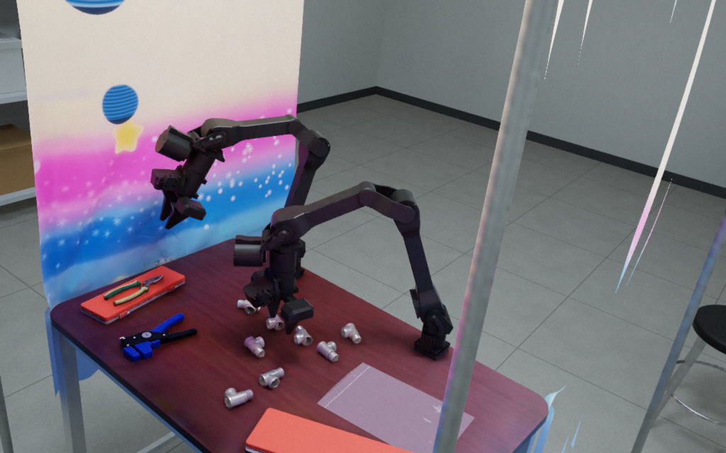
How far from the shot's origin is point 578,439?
2.38m

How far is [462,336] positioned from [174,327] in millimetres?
1057

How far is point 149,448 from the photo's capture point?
1915mm

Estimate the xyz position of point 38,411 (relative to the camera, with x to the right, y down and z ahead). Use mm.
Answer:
(-1106, 632, 2226)

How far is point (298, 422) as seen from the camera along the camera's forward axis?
1.25 meters

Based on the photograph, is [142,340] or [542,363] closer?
[142,340]

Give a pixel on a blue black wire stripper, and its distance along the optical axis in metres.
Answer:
(135, 351), 1.393 metres

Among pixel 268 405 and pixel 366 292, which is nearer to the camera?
pixel 268 405

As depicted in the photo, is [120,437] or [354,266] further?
[354,266]

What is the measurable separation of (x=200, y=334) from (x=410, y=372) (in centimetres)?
48.7

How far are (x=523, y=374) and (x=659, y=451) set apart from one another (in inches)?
22.28

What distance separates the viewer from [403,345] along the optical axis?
5.065 feet

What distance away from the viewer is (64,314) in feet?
4.96

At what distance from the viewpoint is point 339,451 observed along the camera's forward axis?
3.923 feet

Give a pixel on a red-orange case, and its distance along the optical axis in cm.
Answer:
(104, 313), 149.5 cm

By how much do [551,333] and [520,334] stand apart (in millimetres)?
157

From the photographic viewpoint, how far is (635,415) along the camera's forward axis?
8.325 feet

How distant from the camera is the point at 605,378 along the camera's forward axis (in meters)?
2.73

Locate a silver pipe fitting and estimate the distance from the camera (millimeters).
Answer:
(274,374), 1370 millimeters

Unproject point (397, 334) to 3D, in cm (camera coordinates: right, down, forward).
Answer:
(8.3, 26.2, 158.2)
